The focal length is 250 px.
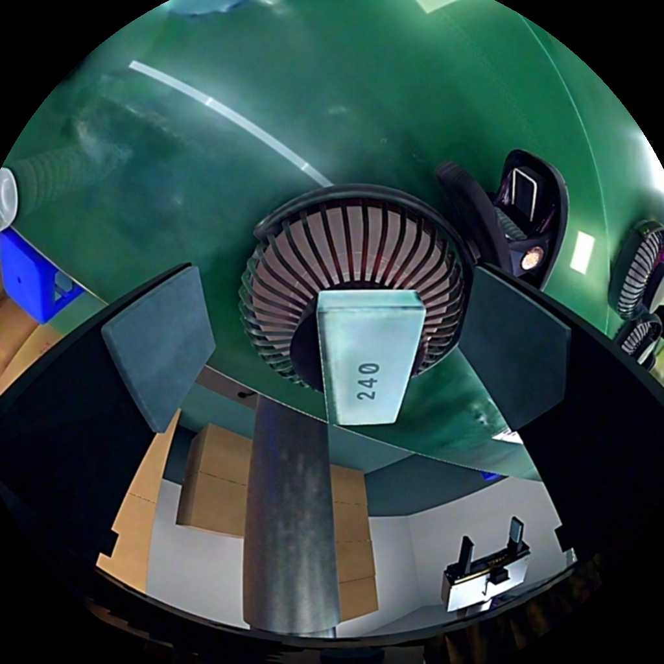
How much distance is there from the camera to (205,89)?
0.280 feet

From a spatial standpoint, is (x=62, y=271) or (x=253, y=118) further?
(x=62, y=271)

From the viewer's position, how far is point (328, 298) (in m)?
0.100

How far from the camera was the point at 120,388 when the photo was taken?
0.037 metres

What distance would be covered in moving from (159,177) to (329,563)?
1.601 ft

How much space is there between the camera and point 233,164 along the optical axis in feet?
0.397

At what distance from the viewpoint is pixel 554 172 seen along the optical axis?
0.230 feet

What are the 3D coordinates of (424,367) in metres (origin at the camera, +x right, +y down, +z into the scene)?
(0.066, 0.025, 0.172)

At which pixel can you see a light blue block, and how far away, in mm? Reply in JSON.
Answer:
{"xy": [372, 360], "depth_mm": 111}

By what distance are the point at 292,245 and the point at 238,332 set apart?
11.6 cm

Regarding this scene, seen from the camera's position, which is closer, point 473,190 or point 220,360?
point 473,190

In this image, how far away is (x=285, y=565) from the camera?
0.245 meters

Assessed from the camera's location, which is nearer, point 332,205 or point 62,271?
point 332,205

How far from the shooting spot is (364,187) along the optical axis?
10.8 cm

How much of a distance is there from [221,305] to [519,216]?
0.225m

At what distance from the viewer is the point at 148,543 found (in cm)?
80.8

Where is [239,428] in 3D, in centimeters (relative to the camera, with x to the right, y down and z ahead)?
(-69.7, 72.6, 174.3)

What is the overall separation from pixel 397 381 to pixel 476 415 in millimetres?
315
